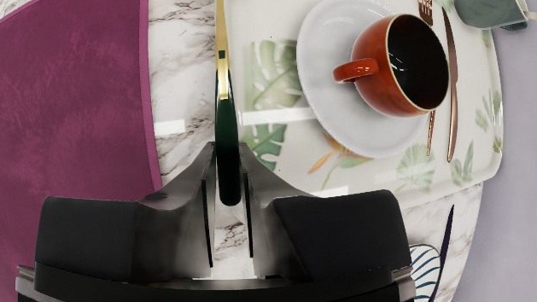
- From the tips of the fingers, how far forward along the approach axis is the brown knife located at (454, 113)?
- 0.050 m.
- Based on this wrist cam shot, is the brown knife located at (454, 113) left of where the TCP is now?
- No.
- Operator question: is the orange-red cup to the gripper's left in this view?
- No.
- Find the depth of the mug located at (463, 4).
- 0.176 m.
